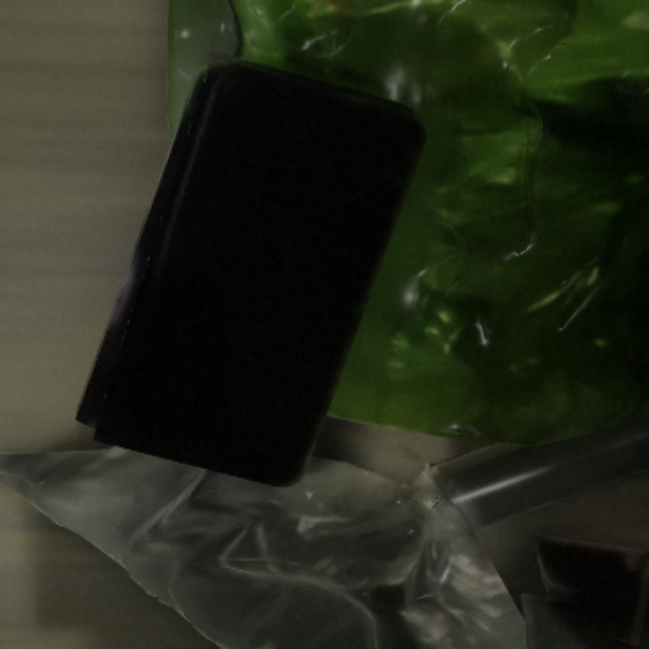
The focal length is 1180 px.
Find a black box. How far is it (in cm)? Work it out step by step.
Pixel: (231, 334)
Edge pixels: (184, 463), (320, 81)
Apparent size = sqrt((320 - 184)^2 + (463 - 81)^2) = 405 px
Actual size ≈ 15.3 cm
Depth = focal length * actual size / apparent size = 1180 * 15.3 / 405 = 44.6 cm
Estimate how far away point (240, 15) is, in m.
0.418
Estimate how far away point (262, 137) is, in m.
0.404
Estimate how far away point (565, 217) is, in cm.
45.1
